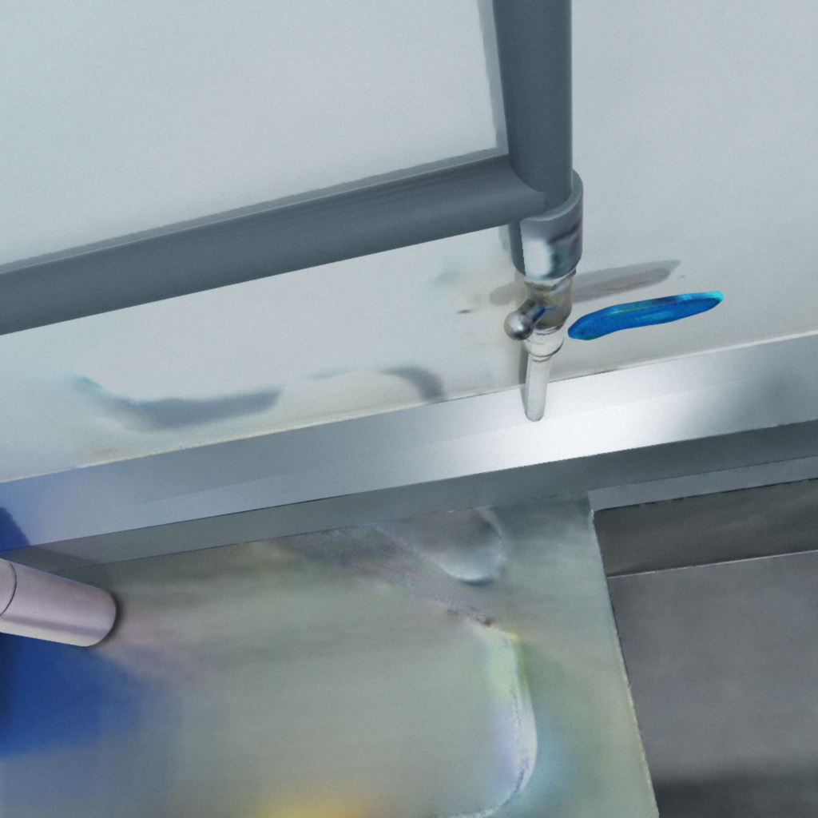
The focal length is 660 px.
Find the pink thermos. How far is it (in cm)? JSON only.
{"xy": [75, 620], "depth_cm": 65.8}
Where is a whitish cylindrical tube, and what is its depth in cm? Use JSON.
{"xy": [532, 387], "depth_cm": 49.6}
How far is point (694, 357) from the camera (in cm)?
52.9
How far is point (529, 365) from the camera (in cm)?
47.3
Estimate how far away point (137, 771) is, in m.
0.64
